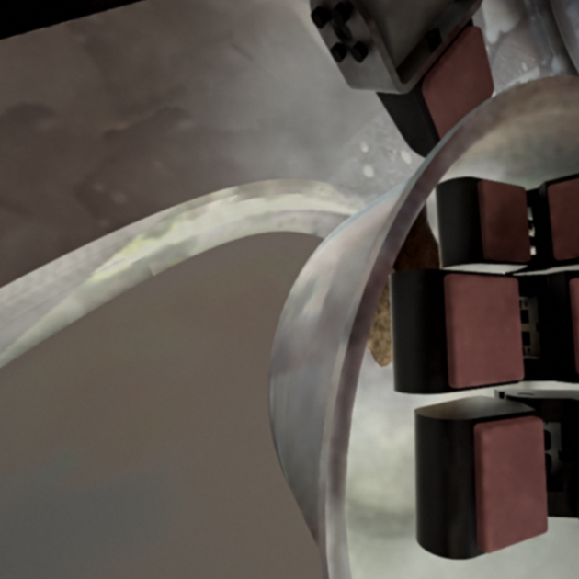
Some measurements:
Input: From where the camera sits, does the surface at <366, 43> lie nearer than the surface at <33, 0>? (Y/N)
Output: Y
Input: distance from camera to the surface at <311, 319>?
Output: 3.4 inches
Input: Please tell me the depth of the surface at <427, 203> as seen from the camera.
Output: 5.6 inches
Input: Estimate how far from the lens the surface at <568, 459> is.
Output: 2.9 inches
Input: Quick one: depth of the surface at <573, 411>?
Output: 2.9 inches
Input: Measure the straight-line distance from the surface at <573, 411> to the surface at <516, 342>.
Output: 1.0 inches
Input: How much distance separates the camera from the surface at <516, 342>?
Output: 2.8 inches
